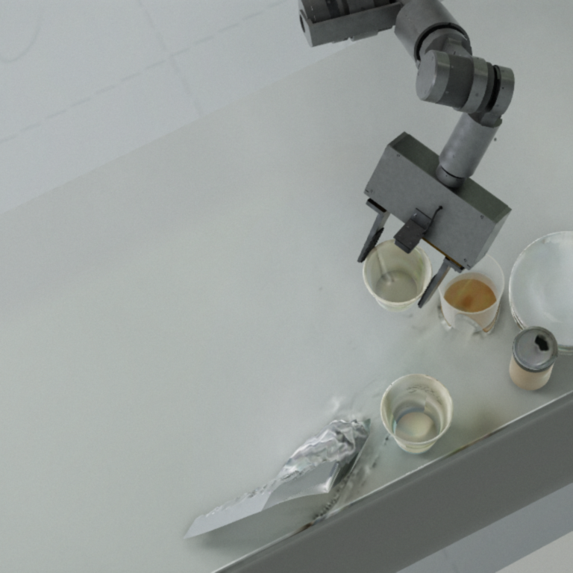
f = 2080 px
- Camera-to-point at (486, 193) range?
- 8.3 feet
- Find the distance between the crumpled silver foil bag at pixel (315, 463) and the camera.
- 8.8 feet
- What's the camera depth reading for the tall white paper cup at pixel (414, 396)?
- 8.8 feet
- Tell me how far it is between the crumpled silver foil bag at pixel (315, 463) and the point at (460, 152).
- 1.6 feet
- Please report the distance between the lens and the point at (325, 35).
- 8.6 feet
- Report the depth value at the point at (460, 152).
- 8.1 feet
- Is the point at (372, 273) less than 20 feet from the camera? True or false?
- True
